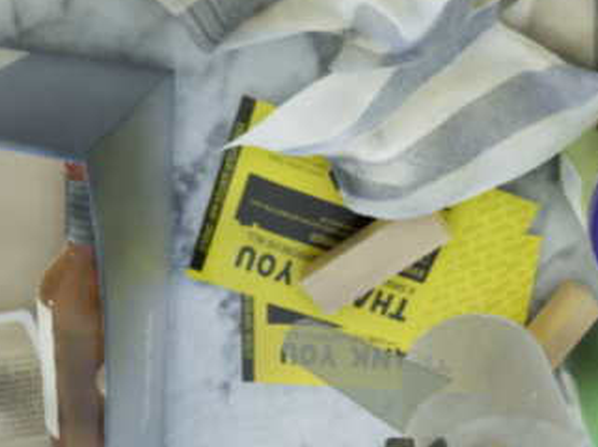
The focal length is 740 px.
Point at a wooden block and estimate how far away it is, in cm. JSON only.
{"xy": [384, 257], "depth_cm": 36.2}
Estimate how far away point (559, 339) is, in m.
0.380
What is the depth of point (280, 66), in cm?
33.8
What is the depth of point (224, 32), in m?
0.283
